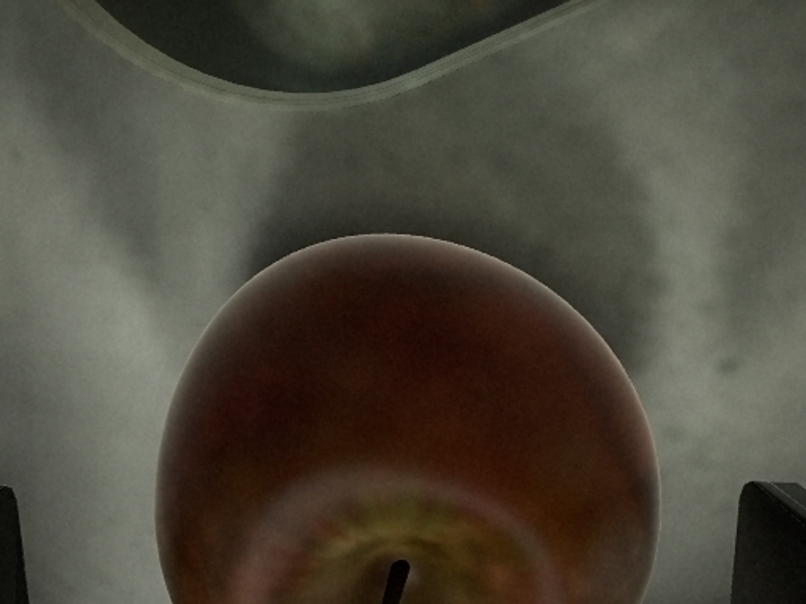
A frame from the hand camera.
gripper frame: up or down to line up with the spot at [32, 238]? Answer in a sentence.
Move up.
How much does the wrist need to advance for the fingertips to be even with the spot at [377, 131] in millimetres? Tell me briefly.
Roughly 21 millimeters ahead of the tips.
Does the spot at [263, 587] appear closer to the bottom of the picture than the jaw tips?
Yes.
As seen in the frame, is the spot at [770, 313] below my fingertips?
No.
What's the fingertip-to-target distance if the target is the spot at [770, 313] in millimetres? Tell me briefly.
Looks like 73 millimeters.
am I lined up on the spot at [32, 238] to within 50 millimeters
no
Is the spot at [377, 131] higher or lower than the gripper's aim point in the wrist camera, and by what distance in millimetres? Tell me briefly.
Should be 52 millimeters up.
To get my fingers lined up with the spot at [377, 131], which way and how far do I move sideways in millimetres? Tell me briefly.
About 1 millimeter to the left, I think.
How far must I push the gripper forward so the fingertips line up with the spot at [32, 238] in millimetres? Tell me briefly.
25 millimeters along the approach axis.
